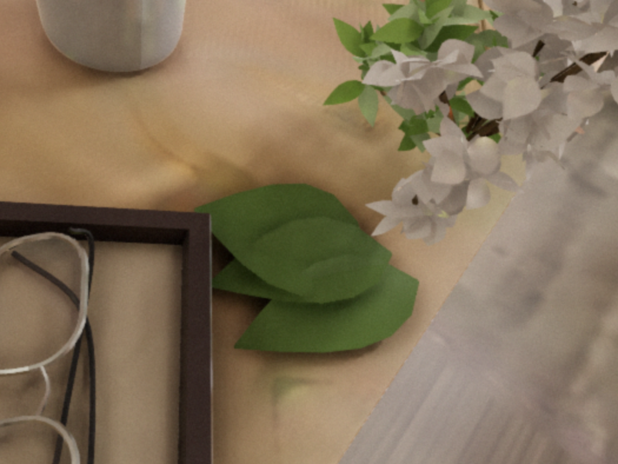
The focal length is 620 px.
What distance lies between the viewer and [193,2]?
1.121 ft

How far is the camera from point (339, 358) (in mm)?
247

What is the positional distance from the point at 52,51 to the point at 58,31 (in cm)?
1.9

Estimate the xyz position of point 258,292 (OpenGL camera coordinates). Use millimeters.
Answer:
(-20, -24, -247)

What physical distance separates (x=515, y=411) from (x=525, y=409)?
22 mm

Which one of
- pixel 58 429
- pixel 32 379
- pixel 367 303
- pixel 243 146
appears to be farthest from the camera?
pixel 243 146

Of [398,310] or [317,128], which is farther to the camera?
[317,128]

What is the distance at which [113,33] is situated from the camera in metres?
0.277

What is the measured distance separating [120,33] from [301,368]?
0.551 feet

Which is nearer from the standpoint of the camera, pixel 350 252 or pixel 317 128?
pixel 350 252

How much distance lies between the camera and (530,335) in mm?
1195

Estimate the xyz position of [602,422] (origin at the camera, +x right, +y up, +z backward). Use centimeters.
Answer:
(51.3, -33.5, -113.1)

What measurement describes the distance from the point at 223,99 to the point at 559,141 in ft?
0.551

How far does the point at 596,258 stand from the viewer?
4.404 feet

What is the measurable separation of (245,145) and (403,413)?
2.769ft

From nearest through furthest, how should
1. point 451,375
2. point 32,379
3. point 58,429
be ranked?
point 58,429
point 32,379
point 451,375

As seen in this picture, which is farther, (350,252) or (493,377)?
(493,377)

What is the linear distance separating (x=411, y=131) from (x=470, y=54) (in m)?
0.049

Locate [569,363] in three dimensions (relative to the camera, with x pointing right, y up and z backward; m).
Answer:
(0.476, -0.242, -1.182)

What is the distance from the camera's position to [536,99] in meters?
0.189

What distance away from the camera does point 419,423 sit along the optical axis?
104.2cm

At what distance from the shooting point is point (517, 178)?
32.7 centimetres

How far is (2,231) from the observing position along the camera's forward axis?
0.223 meters
